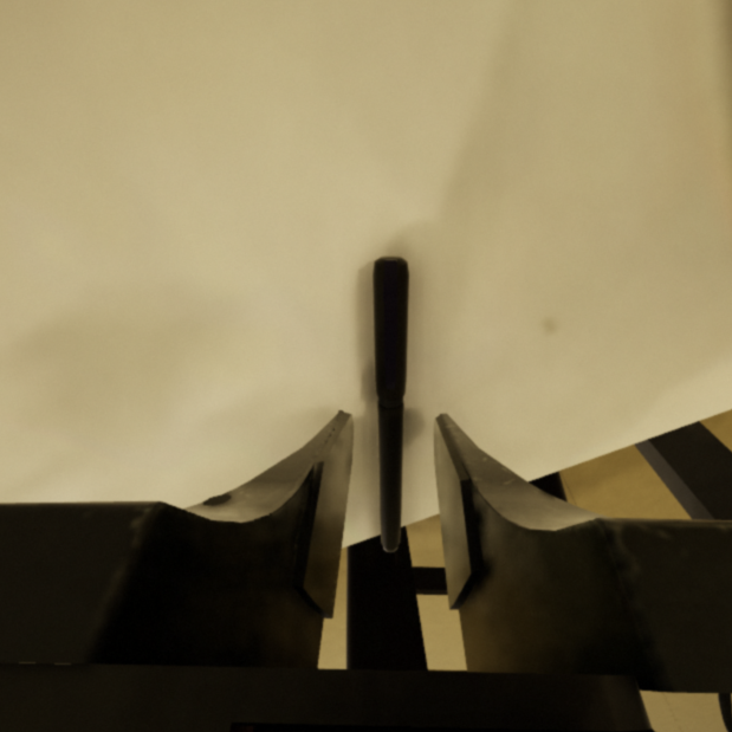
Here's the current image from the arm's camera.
Question: Pick the nearer of the black pen at [388, 503] and the black cylinder at [386, 377].
Answer: the black cylinder

Question: Give me the range from the camera to pixel [549, 506].
Answer: roughly 0.066 m

Question: Depth-wise, which is further back, pixel [515, 662] or pixel [453, 435]?
Answer: pixel [453, 435]

Question: Is it pixel [682, 445] or pixel [280, 473] that's farther from the camera?
Answer: pixel [682, 445]

Question: What's the depth of pixel [286, 636] in this frame?
Answer: roughly 0.073 m

Question: How far is pixel [243, 552] from me, looking through this camera?
Answer: roughly 0.053 m

Question: Give the 3D distance separating the black pen at [388, 503] and pixel [682, 445].
Answer: roughly 0.285 m

Question: How far are pixel [515, 662] and the black cylinder at [386, 377] from each other?
Answer: roughly 0.089 m

